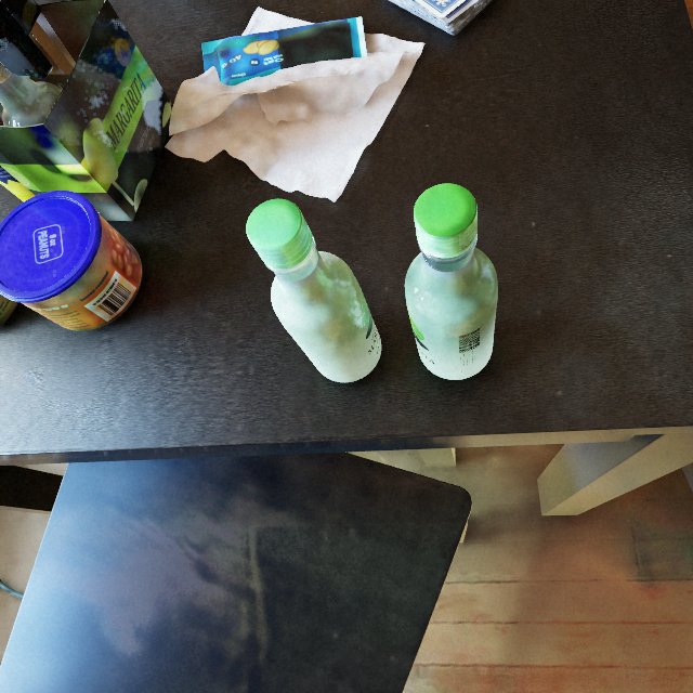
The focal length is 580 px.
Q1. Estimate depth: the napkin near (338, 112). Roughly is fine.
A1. 47 cm

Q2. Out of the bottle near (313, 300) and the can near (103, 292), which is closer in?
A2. the bottle

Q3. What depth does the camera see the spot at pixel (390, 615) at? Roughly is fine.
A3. 59 cm

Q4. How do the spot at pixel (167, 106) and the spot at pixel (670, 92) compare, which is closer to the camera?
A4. the spot at pixel (670, 92)

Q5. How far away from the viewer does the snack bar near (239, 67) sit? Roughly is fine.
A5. 48 cm

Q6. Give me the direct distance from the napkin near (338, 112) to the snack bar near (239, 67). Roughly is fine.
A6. 10 cm

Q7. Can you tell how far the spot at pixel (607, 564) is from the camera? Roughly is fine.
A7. 97 cm

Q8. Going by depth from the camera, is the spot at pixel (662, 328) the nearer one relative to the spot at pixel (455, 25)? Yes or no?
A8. yes

